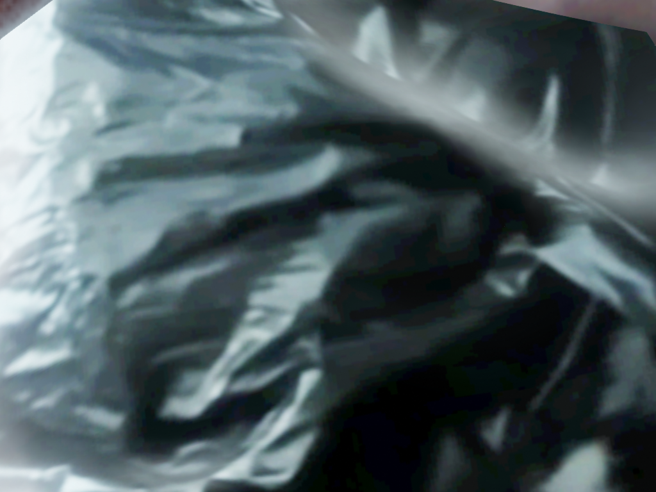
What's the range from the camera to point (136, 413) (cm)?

approx. 56.3 centimetres

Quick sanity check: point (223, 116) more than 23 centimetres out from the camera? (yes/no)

yes

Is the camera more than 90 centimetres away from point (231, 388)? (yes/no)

no

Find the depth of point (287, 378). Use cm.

approx. 54.7 centimetres

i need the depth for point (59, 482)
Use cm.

approx. 55.7 centimetres

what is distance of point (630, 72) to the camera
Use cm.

approx. 63.2 centimetres

